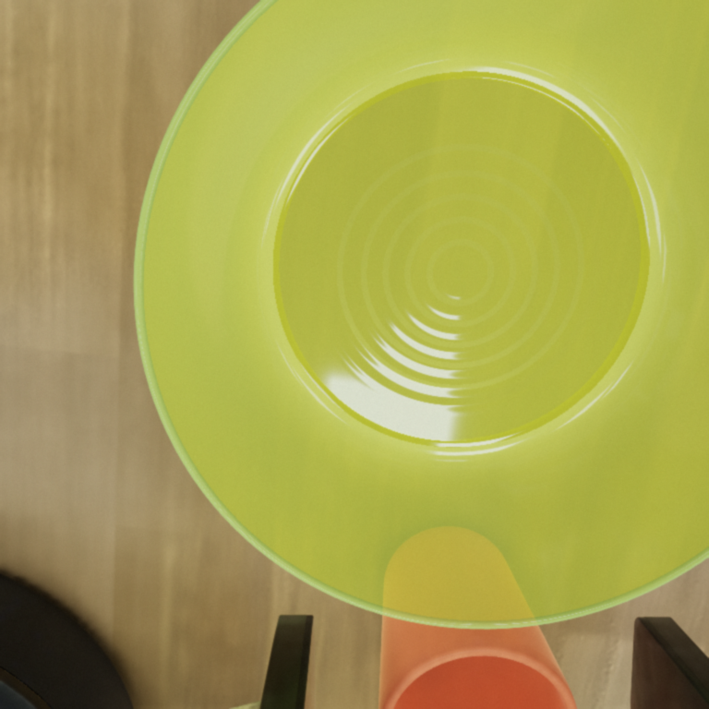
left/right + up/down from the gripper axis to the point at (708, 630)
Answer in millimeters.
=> right by 72 and down by 18
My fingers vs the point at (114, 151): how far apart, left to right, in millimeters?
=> left by 77
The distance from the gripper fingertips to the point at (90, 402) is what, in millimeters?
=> 104
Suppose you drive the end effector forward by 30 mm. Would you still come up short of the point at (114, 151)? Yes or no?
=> no
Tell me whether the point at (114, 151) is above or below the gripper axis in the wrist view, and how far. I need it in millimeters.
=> up by 105
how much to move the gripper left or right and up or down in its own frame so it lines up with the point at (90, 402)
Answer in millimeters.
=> left by 89 and up by 46
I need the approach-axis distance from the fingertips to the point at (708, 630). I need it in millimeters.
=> 39
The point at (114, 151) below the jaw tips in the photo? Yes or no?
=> no
